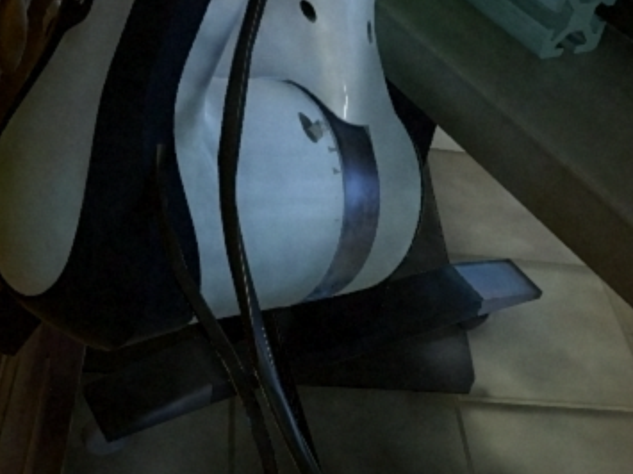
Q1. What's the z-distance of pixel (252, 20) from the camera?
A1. 11.7 in

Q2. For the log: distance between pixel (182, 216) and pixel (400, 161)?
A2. 4.3 in

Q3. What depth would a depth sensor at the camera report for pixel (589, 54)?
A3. 17.0 in

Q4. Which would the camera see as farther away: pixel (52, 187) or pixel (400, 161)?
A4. pixel (400, 161)

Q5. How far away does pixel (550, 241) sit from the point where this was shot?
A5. 61.1 in

